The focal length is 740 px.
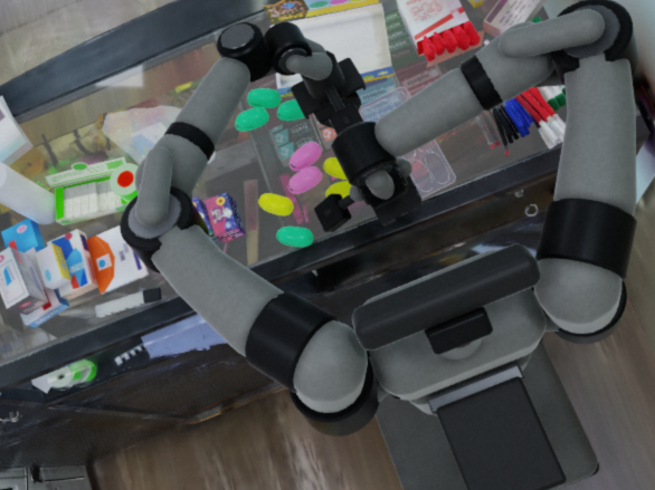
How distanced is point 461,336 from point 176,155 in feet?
1.371

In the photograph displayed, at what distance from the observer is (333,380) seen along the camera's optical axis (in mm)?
718

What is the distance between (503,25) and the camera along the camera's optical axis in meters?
1.187

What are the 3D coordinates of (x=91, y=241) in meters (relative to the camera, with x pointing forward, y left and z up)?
(1.251, 0.397, 0.006)

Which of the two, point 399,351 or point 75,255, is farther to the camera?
point 75,255

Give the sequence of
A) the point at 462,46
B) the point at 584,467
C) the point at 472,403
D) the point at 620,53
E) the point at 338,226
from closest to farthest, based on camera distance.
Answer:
the point at 620,53, the point at 472,403, the point at 338,226, the point at 462,46, the point at 584,467

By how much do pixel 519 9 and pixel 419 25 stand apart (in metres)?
0.164

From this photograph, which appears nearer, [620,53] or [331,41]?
[620,53]

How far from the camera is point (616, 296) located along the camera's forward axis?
70.2 centimetres

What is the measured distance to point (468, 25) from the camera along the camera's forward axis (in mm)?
1178

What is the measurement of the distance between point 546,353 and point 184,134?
50.77 inches

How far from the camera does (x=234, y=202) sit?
1215mm

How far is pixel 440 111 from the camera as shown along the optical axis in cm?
83.4

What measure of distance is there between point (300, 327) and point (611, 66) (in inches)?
16.32

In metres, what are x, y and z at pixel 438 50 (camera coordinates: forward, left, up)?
(1.199, -0.182, 0.319)

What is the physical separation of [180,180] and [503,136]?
527mm

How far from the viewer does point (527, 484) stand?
0.847 metres

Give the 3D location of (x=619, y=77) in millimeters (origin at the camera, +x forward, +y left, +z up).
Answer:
(745, -298, 171)

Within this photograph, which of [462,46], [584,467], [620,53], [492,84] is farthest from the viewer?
[584,467]

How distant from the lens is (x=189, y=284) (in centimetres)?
80.1

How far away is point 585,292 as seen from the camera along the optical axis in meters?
0.689

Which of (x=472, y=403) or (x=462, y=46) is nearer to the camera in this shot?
(x=472, y=403)

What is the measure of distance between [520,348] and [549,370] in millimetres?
1132
